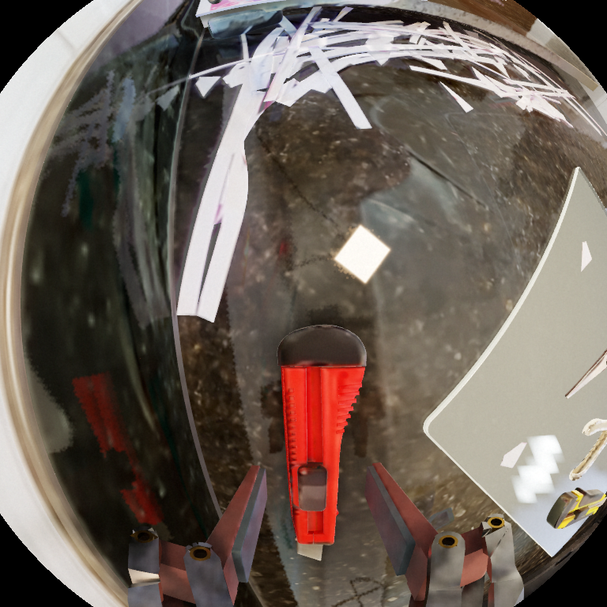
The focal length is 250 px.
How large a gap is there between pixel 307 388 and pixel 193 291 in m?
0.084

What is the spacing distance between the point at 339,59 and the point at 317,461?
0.294 m

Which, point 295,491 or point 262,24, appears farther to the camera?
point 262,24

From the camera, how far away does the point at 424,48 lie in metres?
0.133

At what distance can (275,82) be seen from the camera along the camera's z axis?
0.134 m

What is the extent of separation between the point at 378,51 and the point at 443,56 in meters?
0.075

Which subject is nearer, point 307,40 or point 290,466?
point 290,466

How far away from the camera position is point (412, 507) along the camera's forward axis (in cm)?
6.6

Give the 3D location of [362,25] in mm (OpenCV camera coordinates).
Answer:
(59, -278, 139)

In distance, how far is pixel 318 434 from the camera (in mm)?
122

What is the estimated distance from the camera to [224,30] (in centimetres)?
14.1

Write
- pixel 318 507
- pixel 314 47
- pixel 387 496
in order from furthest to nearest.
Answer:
pixel 314 47 > pixel 318 507 > pixel 387 496

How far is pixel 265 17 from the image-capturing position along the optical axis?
0.450 feet

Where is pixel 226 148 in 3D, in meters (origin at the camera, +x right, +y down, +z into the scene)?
(-0.051, -0.102, 0.141)

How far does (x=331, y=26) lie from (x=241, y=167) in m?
0.195

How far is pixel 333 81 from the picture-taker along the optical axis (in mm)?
138

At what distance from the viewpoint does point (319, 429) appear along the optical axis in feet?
0.400
